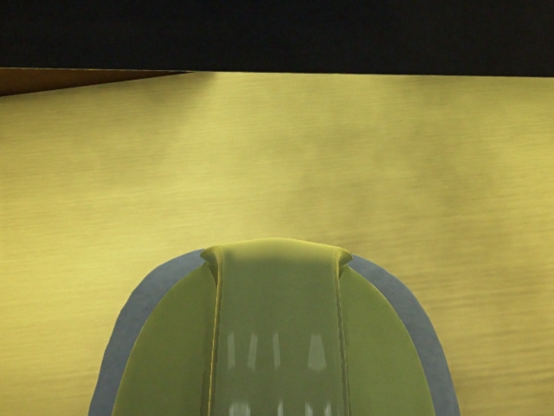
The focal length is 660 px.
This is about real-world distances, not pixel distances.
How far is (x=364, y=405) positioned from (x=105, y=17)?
0.285 feet

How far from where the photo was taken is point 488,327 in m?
0.250

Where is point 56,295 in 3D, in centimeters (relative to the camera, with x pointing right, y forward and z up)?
(-8.7, 26.0, -3.4)

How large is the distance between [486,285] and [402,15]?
0.556 feet

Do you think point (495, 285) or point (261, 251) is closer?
point (261, 251)

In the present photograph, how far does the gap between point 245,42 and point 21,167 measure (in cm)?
21.7

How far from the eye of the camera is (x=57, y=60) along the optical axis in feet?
0.422

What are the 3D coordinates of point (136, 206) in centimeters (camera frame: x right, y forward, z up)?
(-6.2, 29.2, 0.1)

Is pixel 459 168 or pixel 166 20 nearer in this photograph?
pixel 166 20

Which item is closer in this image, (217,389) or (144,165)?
(217,389)

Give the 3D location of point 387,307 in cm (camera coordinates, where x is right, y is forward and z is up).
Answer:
(2.5, 15.1, -2.3)

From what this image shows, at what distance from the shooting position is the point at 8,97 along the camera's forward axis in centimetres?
34.5

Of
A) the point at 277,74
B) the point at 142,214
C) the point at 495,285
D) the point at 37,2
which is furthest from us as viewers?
the point at 277,74

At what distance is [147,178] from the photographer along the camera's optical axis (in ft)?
0.998

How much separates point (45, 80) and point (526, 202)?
0.245 meters

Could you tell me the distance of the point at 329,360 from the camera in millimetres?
96

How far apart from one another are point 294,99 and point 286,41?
22.1 cm

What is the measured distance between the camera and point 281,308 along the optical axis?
10.5 cm

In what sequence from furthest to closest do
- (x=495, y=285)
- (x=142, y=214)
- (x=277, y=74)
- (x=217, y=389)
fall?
(x=277, y=74), (x=142, y=214), (x=495, y=285), (x=217, y=389)

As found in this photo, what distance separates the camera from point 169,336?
0.141 m

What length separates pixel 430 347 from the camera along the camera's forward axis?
14.9cm

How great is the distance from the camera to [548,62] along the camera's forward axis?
126 millimetres

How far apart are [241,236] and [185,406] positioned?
0.520 ft
